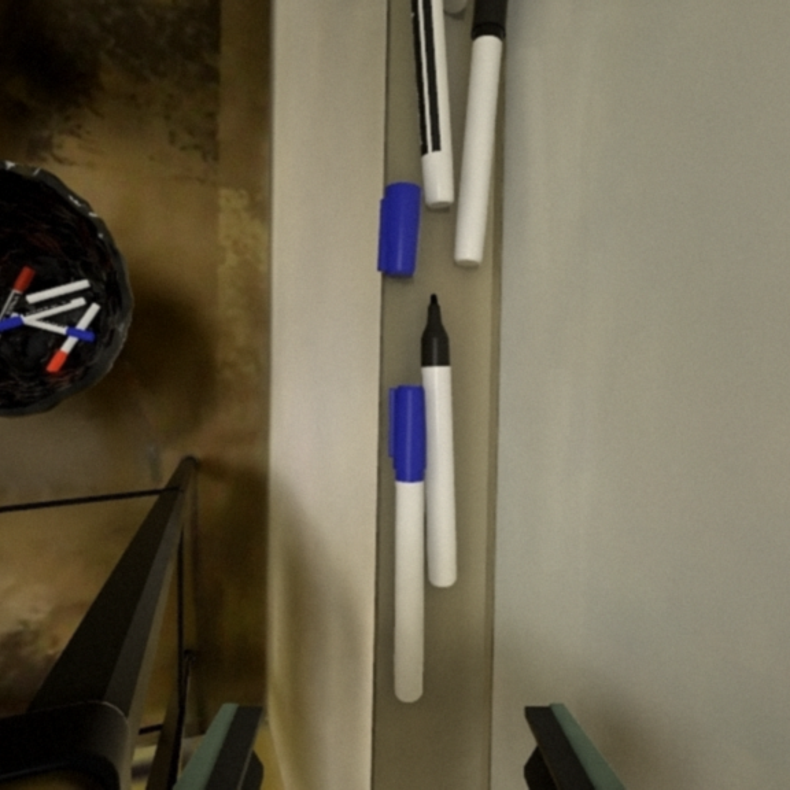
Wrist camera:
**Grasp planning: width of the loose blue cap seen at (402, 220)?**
17 mm

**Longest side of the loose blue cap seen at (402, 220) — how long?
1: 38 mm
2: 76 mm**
1

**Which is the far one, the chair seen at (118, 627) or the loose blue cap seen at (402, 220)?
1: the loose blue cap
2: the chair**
2

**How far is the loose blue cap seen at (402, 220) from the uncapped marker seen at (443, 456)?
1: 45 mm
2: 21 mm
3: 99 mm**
3

